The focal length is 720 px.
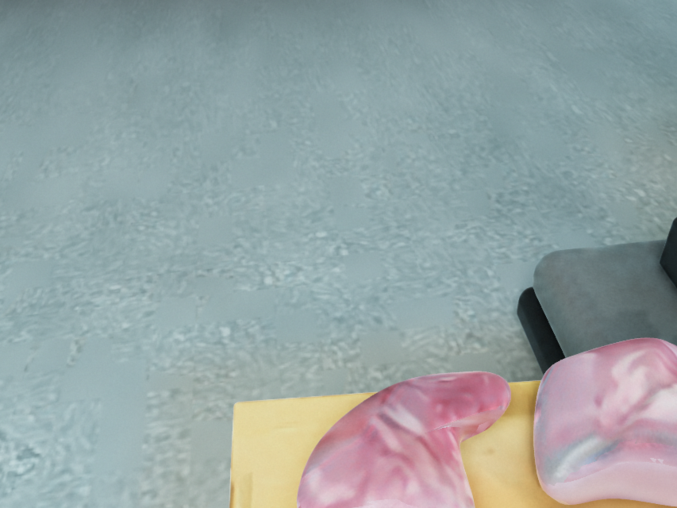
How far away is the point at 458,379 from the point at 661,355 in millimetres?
130

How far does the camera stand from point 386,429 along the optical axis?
433 millimetres

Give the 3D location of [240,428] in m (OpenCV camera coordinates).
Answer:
(-0.066, 0.118, 0.488)

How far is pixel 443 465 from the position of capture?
42.3 centimetres

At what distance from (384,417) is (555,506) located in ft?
0.382

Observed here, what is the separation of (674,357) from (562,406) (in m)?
0.090

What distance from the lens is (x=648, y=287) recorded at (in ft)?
3.177

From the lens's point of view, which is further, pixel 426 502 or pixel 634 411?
pixel 634 411

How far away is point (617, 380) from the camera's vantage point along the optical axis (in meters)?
0.445

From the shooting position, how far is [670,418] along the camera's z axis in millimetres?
415

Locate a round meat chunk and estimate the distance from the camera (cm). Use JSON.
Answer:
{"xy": [663, 401], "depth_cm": 42.6}

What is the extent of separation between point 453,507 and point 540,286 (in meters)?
0.669

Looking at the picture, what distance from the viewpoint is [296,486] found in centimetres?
45.3

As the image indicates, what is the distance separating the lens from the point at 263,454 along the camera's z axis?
1.547 ft

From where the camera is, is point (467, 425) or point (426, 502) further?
point (467, 425)

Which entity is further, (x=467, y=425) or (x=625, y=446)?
(x=467, y=425)

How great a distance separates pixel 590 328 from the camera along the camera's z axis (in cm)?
92.2

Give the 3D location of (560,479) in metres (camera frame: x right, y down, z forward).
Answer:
(0.127, 0.129, 0.411)
